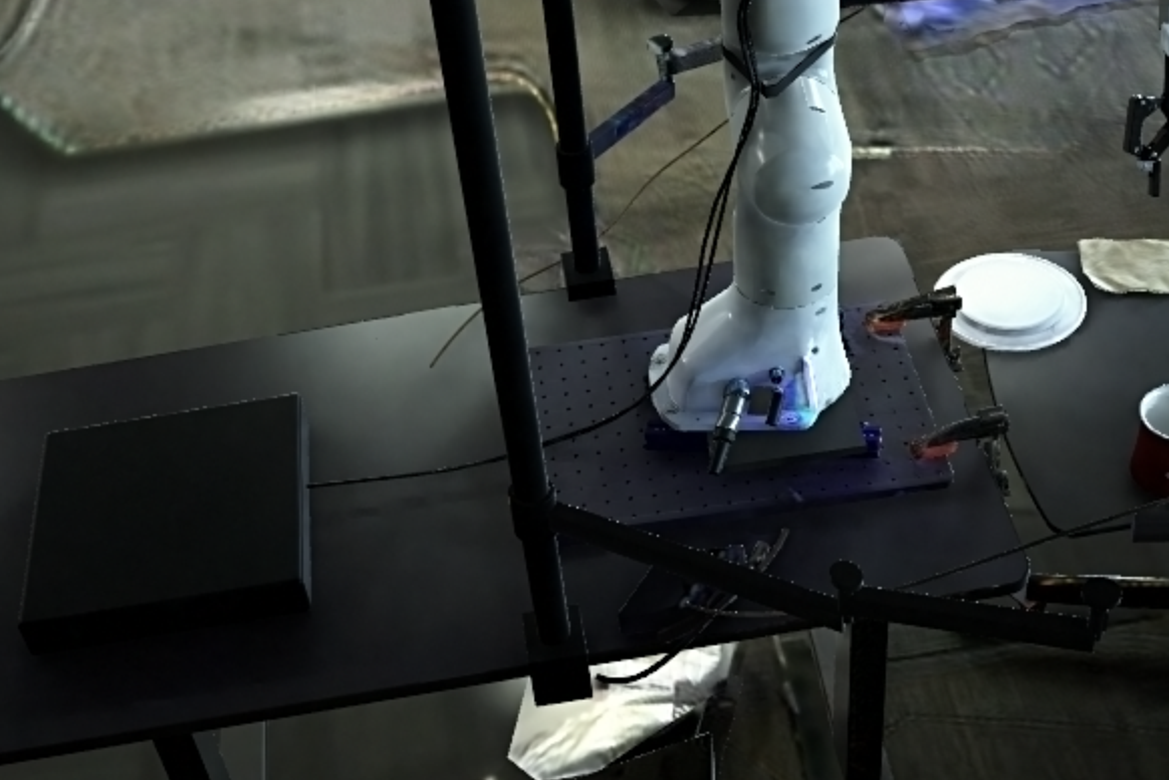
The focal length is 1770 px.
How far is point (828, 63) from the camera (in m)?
1.733
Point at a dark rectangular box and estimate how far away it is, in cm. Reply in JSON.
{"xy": [238, 519], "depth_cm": 190.8}
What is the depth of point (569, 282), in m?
2.180
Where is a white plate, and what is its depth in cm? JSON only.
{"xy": [1021, 284], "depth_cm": 227.4}
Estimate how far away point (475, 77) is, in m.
1.315
